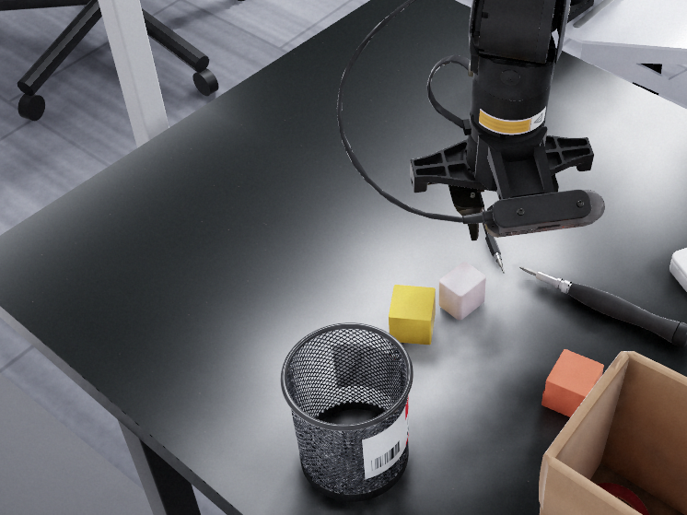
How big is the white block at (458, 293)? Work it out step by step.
Physical span ≈ 4.6 cm
Opposite edges: (441, 307), (483, 274)
Span in the image = √((483 - 441)² + (307 - 274)²) = 53 px
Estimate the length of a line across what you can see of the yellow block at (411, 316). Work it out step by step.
Physical span ≈ 4.7 cm
Opposite edges: (409, 343), (414, 285)
Span in the image = √((414 - 409)² + (343 - 285)²) = 58 px
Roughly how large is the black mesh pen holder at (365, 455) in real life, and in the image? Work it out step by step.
Physical span ≈ 12.9 cm
Opposite edges: (333, 324), (377, 496)
Span in the image = √((377 - 333)² + (496 - 324)²) = 178 px
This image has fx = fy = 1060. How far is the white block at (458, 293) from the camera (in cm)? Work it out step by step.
Distance from the camera = focal length × physical span / span in the image = 1060 × 4.6 / 53 = 92.0 cm
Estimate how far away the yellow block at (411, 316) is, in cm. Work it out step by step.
Distance from the camera = focal length × physical span / span in the image = 1060 × 4.7 / 58 = 85.9 cm
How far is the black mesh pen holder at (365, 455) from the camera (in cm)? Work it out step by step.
Distance from the camera = focal length × physical span / span in the image = 1060 × 12.9 / 178 = 76.8 cm
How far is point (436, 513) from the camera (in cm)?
75.4
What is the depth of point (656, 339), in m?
0.860
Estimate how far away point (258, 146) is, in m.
1.029
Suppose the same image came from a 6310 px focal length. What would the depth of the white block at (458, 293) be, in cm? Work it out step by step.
Distance from the camera = focal length × physical span / span in the image = 6310 × 4.6 / 53 = 547.7 cm
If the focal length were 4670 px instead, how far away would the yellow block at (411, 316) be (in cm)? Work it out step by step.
Distance from the camera = focal length × physical span / span in the image = 4670 × 4.7 / 58 = 378.4 cm
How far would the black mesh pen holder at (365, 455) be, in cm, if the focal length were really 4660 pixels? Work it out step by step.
Distance from the camera = focal length × physical span / span in the image = 4660 × 12.9 / 178 = 337.7 cm
